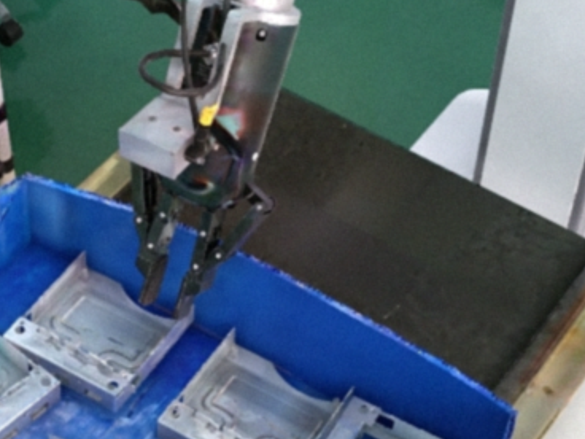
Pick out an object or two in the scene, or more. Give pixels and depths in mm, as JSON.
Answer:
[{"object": "silver metal accessory", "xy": [102, 334], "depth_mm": 1164}]

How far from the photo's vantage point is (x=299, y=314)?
1.126 metres

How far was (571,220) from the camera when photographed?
2130mm

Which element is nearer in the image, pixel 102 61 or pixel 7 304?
pixel 7 304

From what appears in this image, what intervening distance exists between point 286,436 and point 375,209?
502mm

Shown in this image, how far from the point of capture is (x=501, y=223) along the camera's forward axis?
5.122 feet

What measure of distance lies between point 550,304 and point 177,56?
0.653m

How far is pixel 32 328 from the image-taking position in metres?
1.135

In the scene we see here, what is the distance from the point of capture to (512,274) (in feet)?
4.966

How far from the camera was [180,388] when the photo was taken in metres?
1.139

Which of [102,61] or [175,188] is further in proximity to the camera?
[102,61]

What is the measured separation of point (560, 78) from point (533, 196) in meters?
0.232

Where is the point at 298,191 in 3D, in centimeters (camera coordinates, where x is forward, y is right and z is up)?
(158.0, 0.6, 3.1)

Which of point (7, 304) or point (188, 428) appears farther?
point (7, 304)

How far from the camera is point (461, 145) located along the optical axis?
2.389 meters

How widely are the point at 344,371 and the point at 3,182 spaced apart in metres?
1.213

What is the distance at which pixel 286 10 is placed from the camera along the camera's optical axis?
1011 millimetres

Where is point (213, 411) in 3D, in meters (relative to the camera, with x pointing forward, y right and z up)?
(1.118, -0.062, -0.150)
